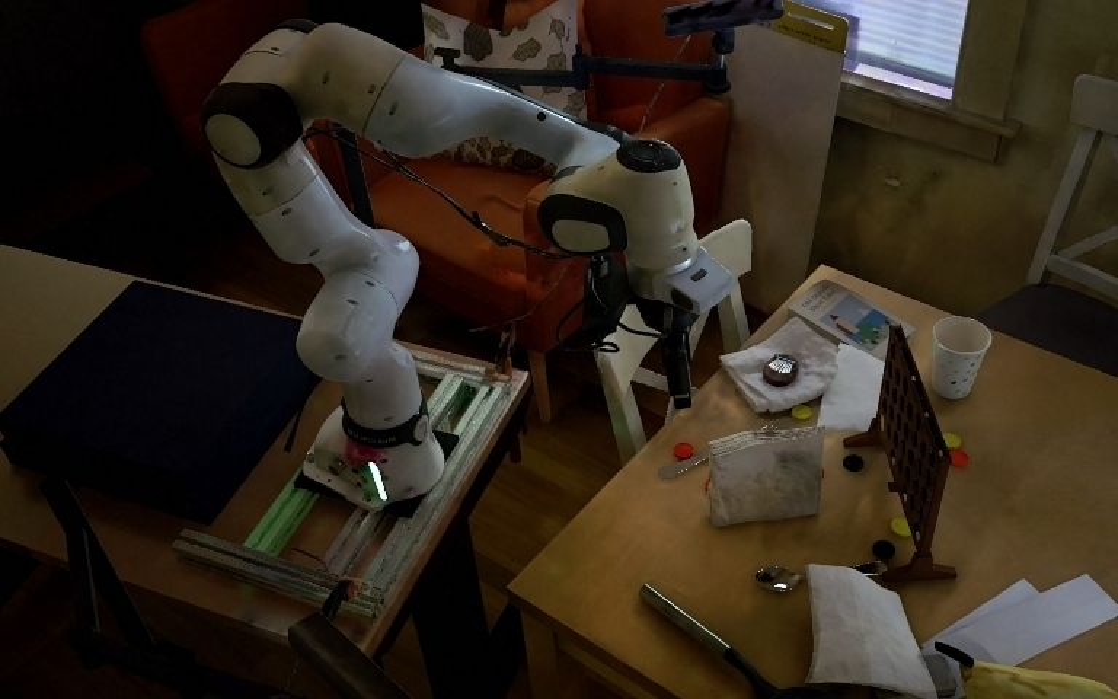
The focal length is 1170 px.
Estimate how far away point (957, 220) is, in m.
2.806
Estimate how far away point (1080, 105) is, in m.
2.300
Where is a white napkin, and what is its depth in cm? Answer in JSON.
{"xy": [885, 642], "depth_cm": 151.5}
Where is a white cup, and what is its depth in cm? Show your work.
Pixel: (957, 338)
Opposite edges: (961, 317), (961, 397)
Size in the image = 397 - 317 = 80 px
Physical size ≈ 12.9 cm
Distance = focal length × physical size / size in the image = 1170 × 12.9 / 80 = 188.7 cm
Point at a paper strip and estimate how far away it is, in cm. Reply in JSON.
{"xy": [1025, 593], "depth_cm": 160.8}
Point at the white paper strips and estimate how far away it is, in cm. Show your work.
Pixel: (1077, 602)
Opposite edges: (1018, 603), (1040, 652)
Size in the image = √((1040 - 1018)² + (652 - 603)²) = 54 px
Physical size ≈ 7.3 cm
Distance = focal length × physical size / size in the image = 1170 × 7.3 / 54 = 158.2 cm
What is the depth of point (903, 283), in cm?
302.1
